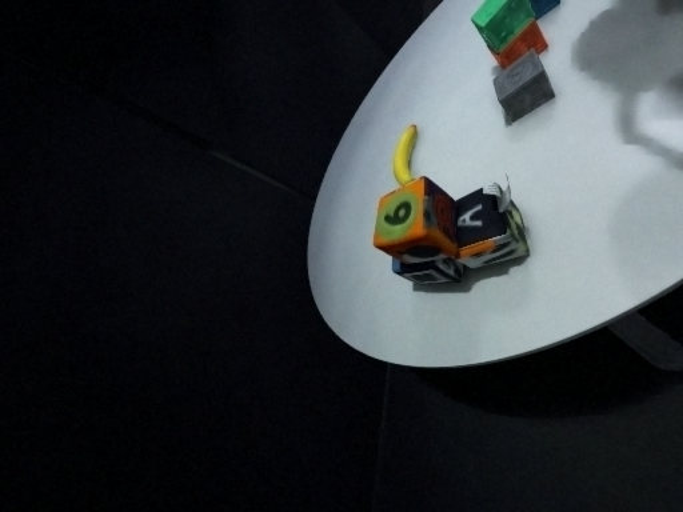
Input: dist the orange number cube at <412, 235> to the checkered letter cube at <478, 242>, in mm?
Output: About 85 mm apart.
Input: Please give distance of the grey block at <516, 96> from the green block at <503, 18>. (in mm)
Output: approx 118 mm
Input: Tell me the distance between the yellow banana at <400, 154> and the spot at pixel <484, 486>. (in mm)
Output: My estimate is 1134 mm.
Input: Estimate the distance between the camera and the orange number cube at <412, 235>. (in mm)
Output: I'd say 257 mm.
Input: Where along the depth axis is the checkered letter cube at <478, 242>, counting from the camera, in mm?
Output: 277 mm from the camera.
